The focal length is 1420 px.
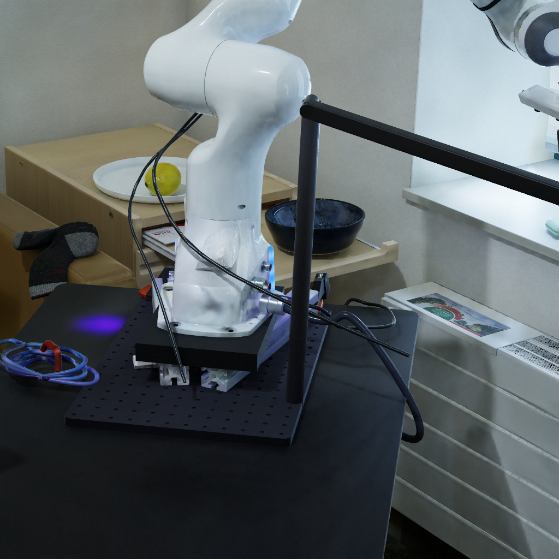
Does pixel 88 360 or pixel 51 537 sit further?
pixel 88 360

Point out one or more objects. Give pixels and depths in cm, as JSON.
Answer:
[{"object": "dark grey socks", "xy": [54, 263], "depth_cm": 253.2}]

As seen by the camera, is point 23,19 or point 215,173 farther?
point 23,19

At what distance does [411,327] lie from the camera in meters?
2.220

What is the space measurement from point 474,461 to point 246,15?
39.03 inches

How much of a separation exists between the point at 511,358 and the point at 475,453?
22.2cm

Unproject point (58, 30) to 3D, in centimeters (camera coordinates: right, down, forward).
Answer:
(-48.3, -54.3, 309.9)

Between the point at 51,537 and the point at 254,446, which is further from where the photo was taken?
the point at 254,446

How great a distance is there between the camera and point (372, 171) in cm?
284.6

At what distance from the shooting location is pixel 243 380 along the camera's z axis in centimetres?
199.7

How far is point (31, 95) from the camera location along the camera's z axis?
3.108m

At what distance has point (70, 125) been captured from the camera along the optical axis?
125.63 inches

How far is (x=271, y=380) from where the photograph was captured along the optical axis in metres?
1.998

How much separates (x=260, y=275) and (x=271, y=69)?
12.42 inches

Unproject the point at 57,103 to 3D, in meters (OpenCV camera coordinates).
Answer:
(-0.493, -0.391, 3.153)

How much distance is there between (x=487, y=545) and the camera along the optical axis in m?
2.586

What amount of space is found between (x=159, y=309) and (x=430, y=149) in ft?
1.881

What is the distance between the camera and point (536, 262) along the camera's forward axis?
2.523 metres
